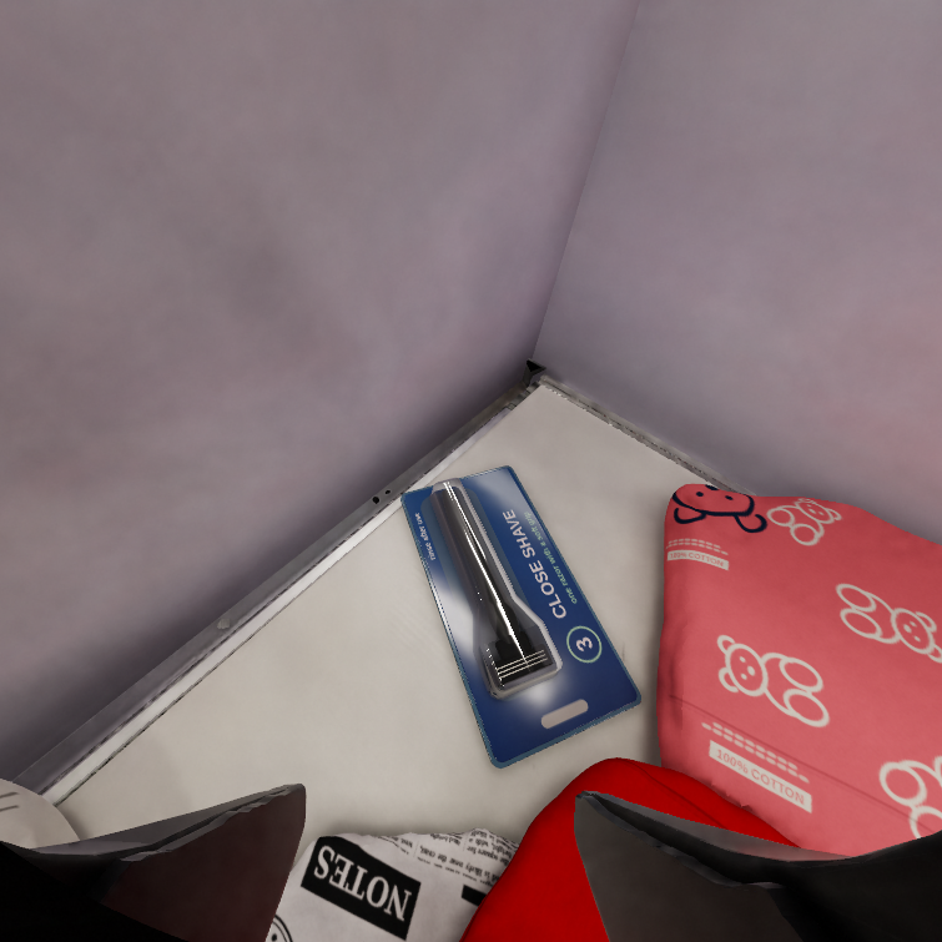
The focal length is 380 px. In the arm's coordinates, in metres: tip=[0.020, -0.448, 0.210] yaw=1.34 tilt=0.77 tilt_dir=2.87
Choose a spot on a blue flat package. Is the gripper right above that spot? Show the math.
Blue flat package: at (478, 558)
Where the gripper would land: (427, 758)
Gap right in the image ≈ 0.033 m
Gap up in the image ≈ 0.115 m
Image right, in the arm's axes = (cos(yaw), sin(yaw)) = (cos(1.34), sin(1.34)) = (0.229, 0.973)
Image up, in the arm's axes = (-sin(yaw), cos(yaw)) = (-0.973, 0.229)
Move = gap right × image right + gap up × image up = 0.033 × (0.229, 0.973) + 0.115 × (-0.973, 0.229) = (-0.104, 0.058) m
New position = tip + move = (0.020, -0.448) + (-0.104, 0.058) = (-0.084, -0.390) m
Length of the move = √((-0.104)² + 0.058²) = 0.119 m
Lined up (within 0.02 m)? 0.119 ≥ 0.02, so no
